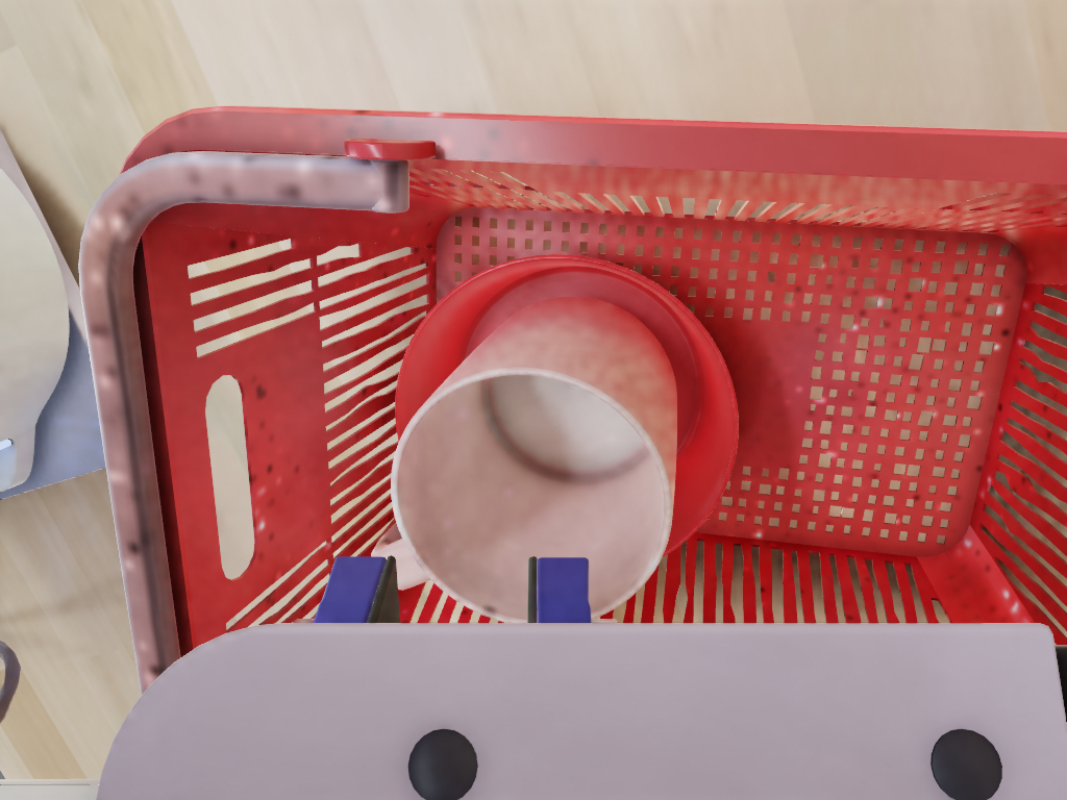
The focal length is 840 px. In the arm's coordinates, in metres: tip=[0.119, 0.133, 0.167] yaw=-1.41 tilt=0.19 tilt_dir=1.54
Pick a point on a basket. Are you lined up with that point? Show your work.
Basket: pixel (131, 279)
Spot straight below the gripper: (571, 370)
Error right in the picture ~ -0.082 m
Error up in the picture ~ 0.059 m
Picture right, in the arm's axes = (cos(yaw), sin(yaw)) = (cos(-1.41), sin(-1.41)) = (0.160, -0.987)
Picture up, in the arm's axes = (-sin(yaw), cos(yaw)) = (0.987, 0.160)
Move = error right * picture right + error up * picture up = -0.082 * (0.160, -0.987) + 0.059 * (0.987, 0.160) = (0.045, 0.090) m
Goal = tip + move = (0.119, 0.133) + (0.045, 0.090) = (0.164, 0.223) m
Length of the move = sqrt(0.045**2 + 0.090**2) = 0.101 m
Lined up (within 0.02 m)? 0.101 >= 0.02, so no
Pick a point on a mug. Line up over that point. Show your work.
Mug: pixel (577, 399)
Spot straight below the gripper: (571, 370)
Error right in the picture ~ 0.002 m
Error up in the picture ~ -0.011 m
Picture right, in the arm's axes = (cos(yaw), sin(yaw)) = (cos(-1.41), sin(-1.41)) = (0.160, -0.987)
Picture up, in the arm's axes = (-sin(yaw), cos(yaw)) = (0.987, 0.160)
Move = error right * picture right + error up * picture up = 0.002 * (0.160, -0.987) + (-0.011) * (0.987, 0.160) = (-0.011, -0.004) m
Goal = tip + move = (0.119, 0.133) + (-0.011, -0.004) = (0.108, 0.129) m
Length of the move = sqrt((-0.011)**2 + (-0.004)**2) = 0.012 m
Already lined up (within 0.02 m)? 0.012 < 0.02, so yes
